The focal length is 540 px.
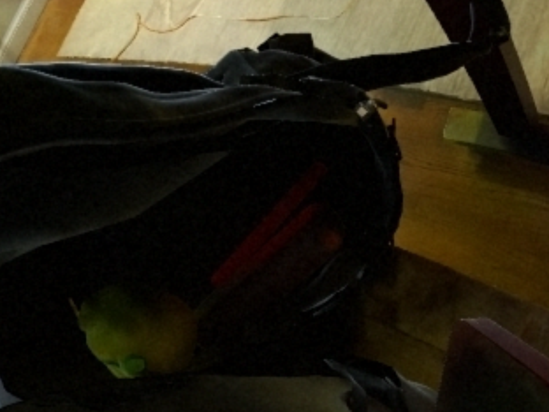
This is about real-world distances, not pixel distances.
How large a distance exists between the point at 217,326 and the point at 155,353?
0.221 ft

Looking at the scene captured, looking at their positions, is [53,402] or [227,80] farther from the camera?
[227,80]

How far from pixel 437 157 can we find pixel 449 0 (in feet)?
1.905

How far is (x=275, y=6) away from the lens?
169.4 cm

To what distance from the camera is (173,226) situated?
1.640 ft

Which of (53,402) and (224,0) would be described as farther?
(224,0)

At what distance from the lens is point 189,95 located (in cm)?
17.9

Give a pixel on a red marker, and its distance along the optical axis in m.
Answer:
[298,196], 0.406 m

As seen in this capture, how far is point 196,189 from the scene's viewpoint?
1.640 feet

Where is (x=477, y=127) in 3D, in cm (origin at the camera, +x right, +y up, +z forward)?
(43.7, 17.0, 109.2)

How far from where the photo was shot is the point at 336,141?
0.430 meters

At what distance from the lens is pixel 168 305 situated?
35.9 cm

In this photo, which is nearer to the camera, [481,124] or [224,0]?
[481,124]

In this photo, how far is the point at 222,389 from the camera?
26.4cm

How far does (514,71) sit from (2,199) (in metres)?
0.844

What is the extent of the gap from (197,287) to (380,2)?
124.6cm

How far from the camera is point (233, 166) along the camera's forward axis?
48.5cm

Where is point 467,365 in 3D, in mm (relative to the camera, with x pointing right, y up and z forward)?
(31, -24, 78)

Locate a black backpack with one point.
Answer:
[13,213]
